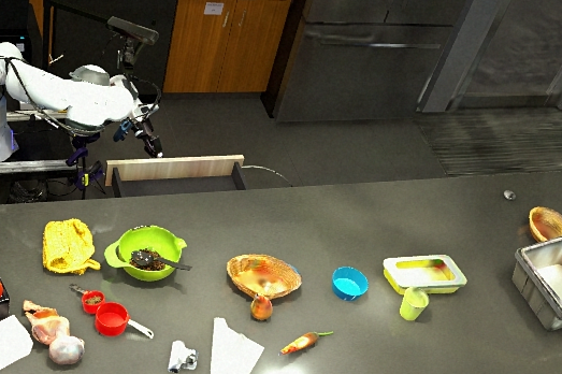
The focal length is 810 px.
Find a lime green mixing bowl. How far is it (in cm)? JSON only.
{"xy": [166, 246], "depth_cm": 250.4}
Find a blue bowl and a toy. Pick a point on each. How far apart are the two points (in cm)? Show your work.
Blue bowl: at (344, 286), depth ≈ 261.2 cm
Toy: at (68, 347), depth ≈ 213.4 cm
Gap across the image ≈ 78.2 cm
Depth gap = 261.2 − 213.4 = 47.8 cm
Straight-line distance = √(gap across the image² + depth gap²) = √(78.2² + 47.8²) = 91.7 cm
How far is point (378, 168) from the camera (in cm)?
457.0
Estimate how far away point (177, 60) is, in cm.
430.9
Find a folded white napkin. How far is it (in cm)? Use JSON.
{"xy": [232, 367], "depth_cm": 229.4}
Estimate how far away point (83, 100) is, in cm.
243.4
